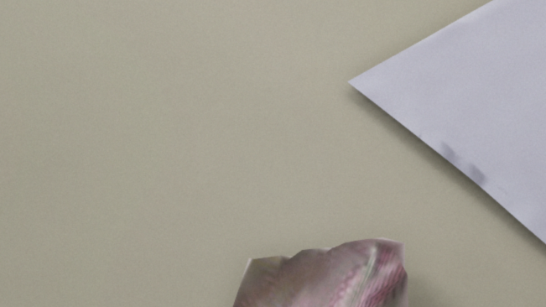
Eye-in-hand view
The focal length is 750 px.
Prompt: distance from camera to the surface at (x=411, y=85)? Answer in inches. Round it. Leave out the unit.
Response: 11

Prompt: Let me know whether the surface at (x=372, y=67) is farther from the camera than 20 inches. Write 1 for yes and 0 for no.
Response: 0

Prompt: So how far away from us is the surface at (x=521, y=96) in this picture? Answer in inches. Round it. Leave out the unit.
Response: 10

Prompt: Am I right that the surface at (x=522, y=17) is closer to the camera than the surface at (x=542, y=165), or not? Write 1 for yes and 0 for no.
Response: 0

